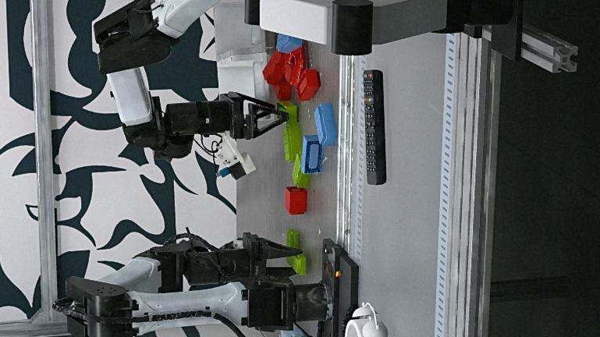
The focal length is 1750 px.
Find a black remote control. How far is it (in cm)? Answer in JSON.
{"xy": [378, 111], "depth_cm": 259.8}
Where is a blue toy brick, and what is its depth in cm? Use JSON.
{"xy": [322, 121], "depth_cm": 287.8}
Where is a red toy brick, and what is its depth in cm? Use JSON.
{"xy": [297, 201], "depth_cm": 307.7}
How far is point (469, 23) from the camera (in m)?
2.092
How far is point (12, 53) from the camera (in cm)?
347.6
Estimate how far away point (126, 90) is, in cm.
294.3
